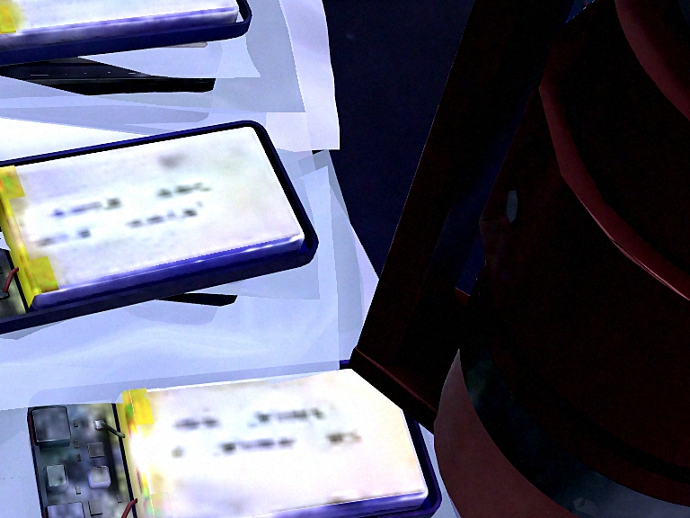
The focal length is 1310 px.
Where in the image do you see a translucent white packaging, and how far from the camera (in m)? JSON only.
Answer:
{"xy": [217, 56], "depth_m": 0.540}

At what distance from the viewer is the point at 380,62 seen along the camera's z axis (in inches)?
27.17

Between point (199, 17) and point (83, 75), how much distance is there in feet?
0.172

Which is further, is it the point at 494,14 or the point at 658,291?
the point at 494,14

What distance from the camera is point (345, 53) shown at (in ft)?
2.254

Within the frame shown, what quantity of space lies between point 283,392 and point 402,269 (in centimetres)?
24.1

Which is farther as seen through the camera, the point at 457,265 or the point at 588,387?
the point at 457,265

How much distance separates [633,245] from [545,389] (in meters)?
0.041

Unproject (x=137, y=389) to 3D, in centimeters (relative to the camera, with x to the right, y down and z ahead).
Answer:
(-7.2, 4.6, 45.9)

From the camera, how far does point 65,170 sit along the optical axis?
1.541 feet

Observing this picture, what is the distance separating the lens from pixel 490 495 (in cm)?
23.5

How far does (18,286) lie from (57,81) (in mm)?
119

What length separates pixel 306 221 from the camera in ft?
1.604

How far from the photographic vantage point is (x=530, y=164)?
0.193 m

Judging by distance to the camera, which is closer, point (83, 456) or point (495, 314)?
point (495, 314)

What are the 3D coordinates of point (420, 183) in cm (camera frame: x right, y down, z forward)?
(1.3, -1.3, 22.4)

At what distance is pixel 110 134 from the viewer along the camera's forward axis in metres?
0.501

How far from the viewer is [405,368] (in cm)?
26.2

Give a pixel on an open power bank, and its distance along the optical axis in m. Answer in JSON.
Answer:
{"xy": [216, 181], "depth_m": 0.484}
